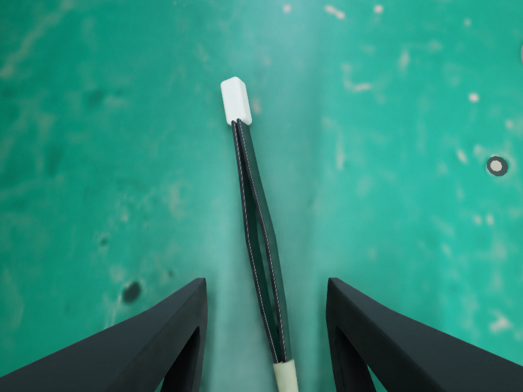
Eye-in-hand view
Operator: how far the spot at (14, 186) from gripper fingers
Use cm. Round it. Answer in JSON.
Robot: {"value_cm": 11}
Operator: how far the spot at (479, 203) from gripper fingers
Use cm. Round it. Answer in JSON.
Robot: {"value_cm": 9}
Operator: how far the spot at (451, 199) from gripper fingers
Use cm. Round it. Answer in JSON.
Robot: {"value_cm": 9}
